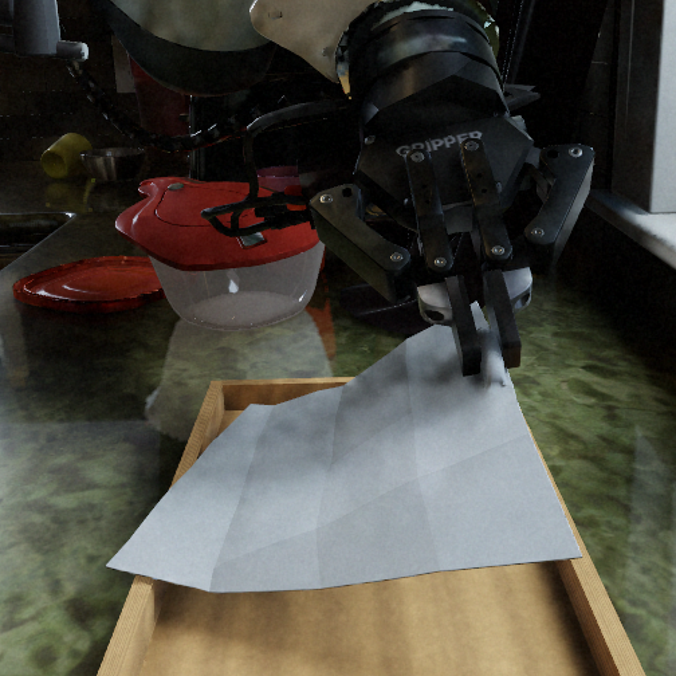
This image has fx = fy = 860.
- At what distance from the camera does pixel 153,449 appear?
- The depth is 50.4 centimeters.
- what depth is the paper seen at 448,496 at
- Maybe 31.1 centimeters.
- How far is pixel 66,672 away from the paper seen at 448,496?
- Just about 16.0 centimeters.
